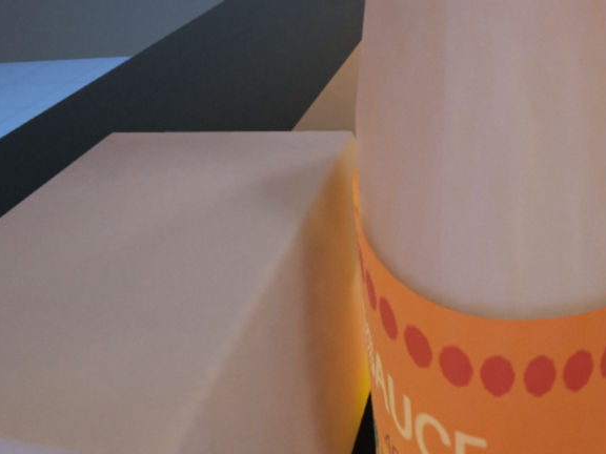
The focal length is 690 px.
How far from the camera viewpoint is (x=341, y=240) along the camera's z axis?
20.3 centimetres

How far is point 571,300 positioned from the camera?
0.12 meters

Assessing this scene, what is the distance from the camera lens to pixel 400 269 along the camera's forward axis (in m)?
0.14

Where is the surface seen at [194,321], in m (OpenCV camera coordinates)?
(-0.022, 0.019, 0.136)

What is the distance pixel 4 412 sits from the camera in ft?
0.39

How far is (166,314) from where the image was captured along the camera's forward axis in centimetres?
13.9

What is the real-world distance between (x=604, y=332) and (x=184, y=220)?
9.9 centimetres

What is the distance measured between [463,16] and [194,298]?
7.5cm

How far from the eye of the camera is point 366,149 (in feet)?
0.48

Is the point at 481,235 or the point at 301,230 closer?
the point at 481,235

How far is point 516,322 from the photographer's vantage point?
0.408ft

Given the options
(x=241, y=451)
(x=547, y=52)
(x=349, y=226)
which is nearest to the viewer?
(x=547, y=52)

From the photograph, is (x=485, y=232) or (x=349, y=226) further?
(x=349, y=226)

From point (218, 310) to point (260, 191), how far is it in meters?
0.05

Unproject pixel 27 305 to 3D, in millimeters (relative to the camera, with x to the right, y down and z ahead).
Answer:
(-60, 17, 148)

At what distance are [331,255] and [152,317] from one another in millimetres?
68

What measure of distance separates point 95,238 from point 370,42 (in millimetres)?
83

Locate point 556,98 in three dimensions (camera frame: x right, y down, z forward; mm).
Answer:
(41, -21, 113)

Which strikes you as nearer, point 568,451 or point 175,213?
point 568,451

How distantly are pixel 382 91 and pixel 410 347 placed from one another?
5.2cm

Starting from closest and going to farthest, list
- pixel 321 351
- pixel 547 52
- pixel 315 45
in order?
pixel 547 52 < pixel 321 351 < pixel 315 45

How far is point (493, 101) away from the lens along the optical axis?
0.11 metres

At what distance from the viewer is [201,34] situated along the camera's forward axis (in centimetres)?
81.2
